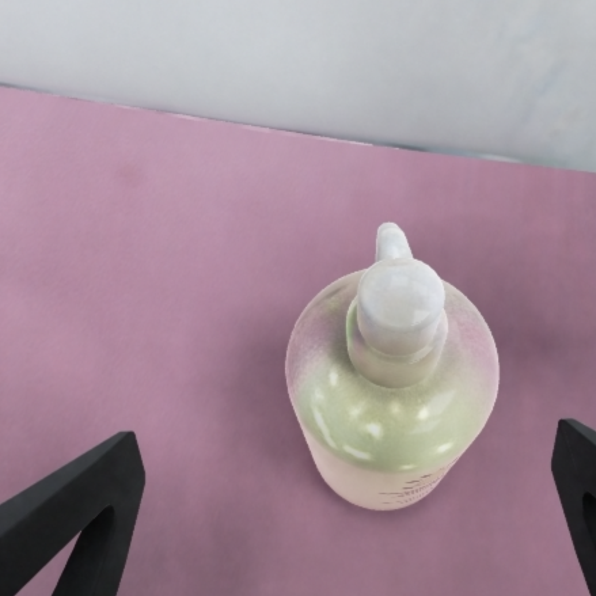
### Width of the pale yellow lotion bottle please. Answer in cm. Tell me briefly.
7.5 centimetres, roughly.

